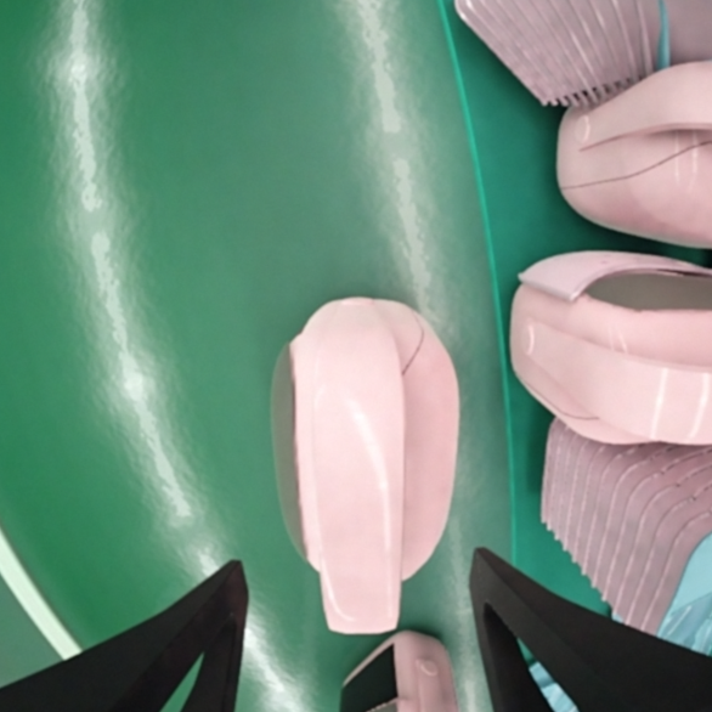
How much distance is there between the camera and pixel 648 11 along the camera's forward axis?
7.9 cm

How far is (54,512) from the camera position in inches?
9.91

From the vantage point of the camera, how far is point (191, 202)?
7.84 inches

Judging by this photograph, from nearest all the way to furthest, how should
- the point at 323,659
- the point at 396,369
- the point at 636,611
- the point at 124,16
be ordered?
the point at 396,369, the point at 636,611, the point at 124,16, the point at 323,659

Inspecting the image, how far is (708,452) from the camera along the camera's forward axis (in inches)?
5.53

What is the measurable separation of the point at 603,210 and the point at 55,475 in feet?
1.155

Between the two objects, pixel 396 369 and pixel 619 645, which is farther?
pixel 396 369

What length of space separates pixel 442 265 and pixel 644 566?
0.163 meters

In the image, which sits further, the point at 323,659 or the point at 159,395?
the point at 323,659

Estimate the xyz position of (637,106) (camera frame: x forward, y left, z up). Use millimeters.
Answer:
(105, -91, 82)

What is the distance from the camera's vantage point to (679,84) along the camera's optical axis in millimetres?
85

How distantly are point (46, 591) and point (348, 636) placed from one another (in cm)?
26.6

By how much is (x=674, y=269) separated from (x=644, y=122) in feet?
0.192

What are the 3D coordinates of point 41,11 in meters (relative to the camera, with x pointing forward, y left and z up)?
(0.162, 0.201, 0.213)

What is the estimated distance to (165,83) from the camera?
181 millimetres

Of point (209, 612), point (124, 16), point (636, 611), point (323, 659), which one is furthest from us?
point (323, 659)

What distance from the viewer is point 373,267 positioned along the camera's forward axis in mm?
208

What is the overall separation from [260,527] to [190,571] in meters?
0.072

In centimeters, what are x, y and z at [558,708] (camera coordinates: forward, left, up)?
(26.0, -16.9, -30.6)

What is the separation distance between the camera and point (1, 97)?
17.6 cm

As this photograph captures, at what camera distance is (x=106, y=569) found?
264mm

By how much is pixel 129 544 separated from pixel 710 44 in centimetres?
38.5

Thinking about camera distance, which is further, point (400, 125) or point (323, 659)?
point (323, 659)
